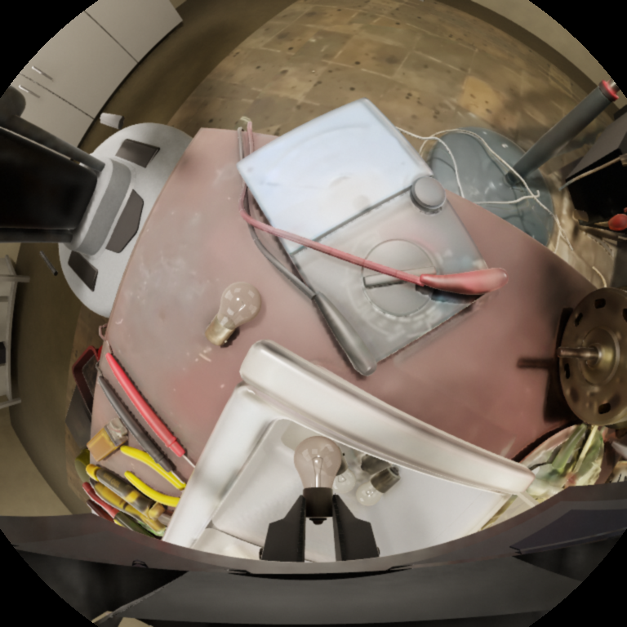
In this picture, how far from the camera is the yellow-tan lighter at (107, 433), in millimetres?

180 mm

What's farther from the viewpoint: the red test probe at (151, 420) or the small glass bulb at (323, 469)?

the red test probe

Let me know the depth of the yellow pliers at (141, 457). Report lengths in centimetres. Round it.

18 cm

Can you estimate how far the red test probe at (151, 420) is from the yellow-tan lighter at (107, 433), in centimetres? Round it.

8 cm

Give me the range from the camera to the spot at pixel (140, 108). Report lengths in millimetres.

755 mm

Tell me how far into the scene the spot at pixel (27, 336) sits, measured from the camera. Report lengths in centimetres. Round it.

92 cm

